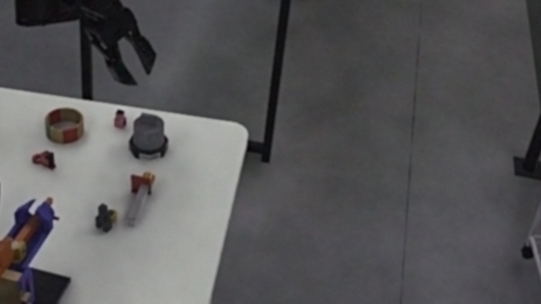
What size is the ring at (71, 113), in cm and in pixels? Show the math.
Real span ≈ 7.4 cm
Edges: (44, 125), (83, 125)
Span in the image = 83 - 44 = 39 px
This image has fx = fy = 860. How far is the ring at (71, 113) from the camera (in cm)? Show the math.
Distance = focal length * real span / span in the image = 860 * 7.4 / 39 = 163.2 cm
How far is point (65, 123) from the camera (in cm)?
175.1
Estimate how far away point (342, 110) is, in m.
3.197
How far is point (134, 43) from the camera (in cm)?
164.2
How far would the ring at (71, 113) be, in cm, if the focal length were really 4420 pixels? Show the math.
Distance = focal length * real span / span in the image = 4420 * 7.4 / 39 = 838.7 cm
